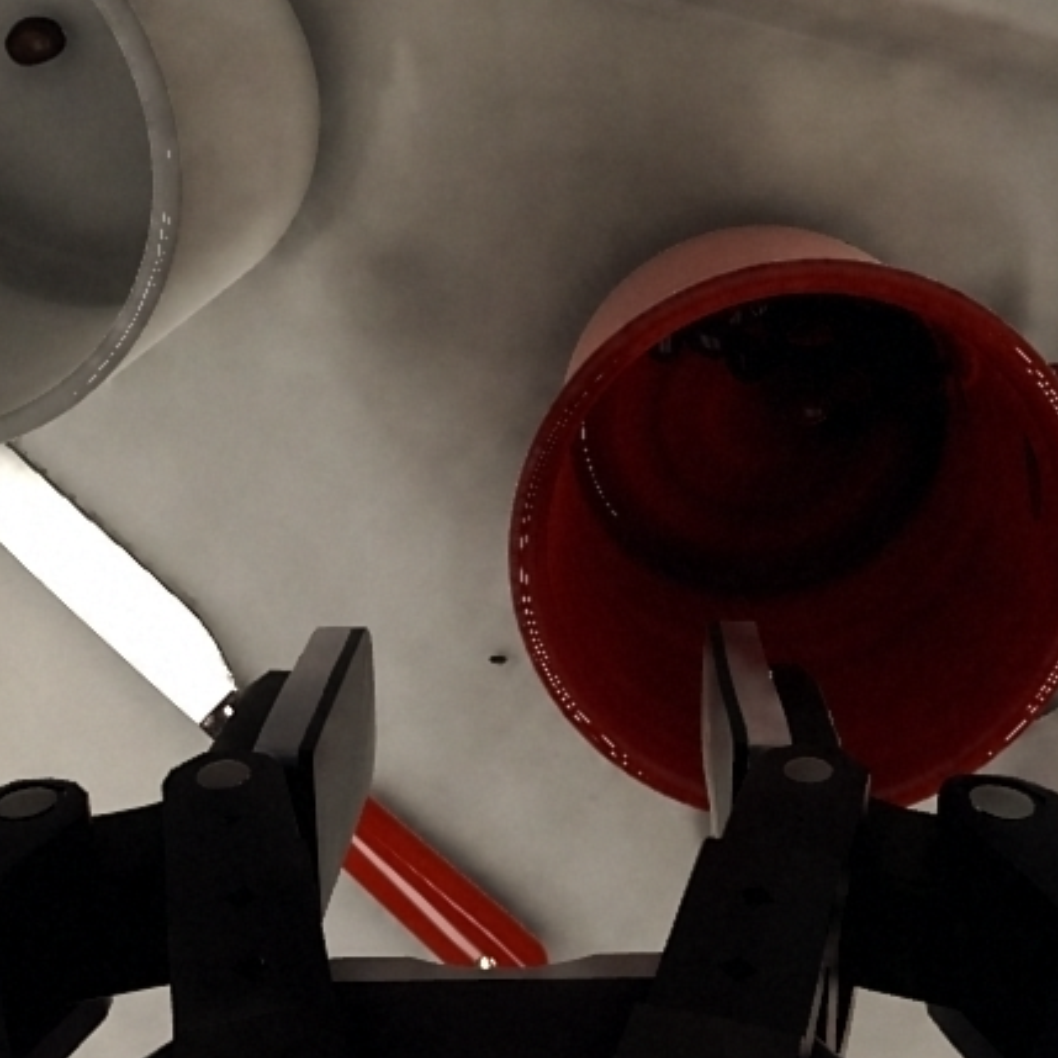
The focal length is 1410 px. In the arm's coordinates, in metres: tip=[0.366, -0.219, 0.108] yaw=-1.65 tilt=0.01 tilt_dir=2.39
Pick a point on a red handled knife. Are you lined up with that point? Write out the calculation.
Red handled knife: pixel (193, 672)
Where the gripper would land: (546, 584)
Offset right in the image ~ -0.078 m
Offset up in the image ~ -0.051 m
Image right, in the arm's axes = (cos(yaw), sin(yaw)) = (cos(-1.65), sin(-1.65)) = (-0.079, -0.997)
Image up, in the arm's axes = (-sin(yaw), cos(yaw)) = (0.997, -0.079)
Move = offset right * image right + offset up * image up = -0.078 * (-0.079, -0.997) + (-0.051) * (0.997, -0.079) = (-0.045, 0.082) m
Goal = tip + move = (0.366, -0.219) + (-0.045, 0.082) = (0.321, -0.137) m
Length of the move = sqrt((-0.045)**2 + 0.082**2) = 0.094 m
Lined up (within 0.02 m)? 0.094 >= 0.02, so no
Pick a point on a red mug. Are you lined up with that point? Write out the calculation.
Red mug: pixel (889, 607)
Where the gripper would land: (546, 584)
Offset right in the image ~ 0.064 m
Offset up in the image ~ -0.026 m
Image right, in the arm's axes = (cos(yaw), sin(yaw)) = (cos(-1.65), sin(-1.65)) = (-0.079, -0.997)
Image up, in the arm's axes = (-sin(yaw), cos(yaw)) = (0.997, -0.079)
Move = offset right * image right + offset up * image up = 0.064 * (-0.079, -0.997) + (-0.026) * (0.997, -0.079) = (-0.031, -0.062) m
Goal = tip + move = (0.366, -0.219) + (-0.031, -0.062) = (0.335, -0.281) m
Length of the move = sqrt((-0.031)**2 + (-0.062)**2) = 0.069 m
Lined up (within 0.02 m)? 0.069 >= 0.02, so no
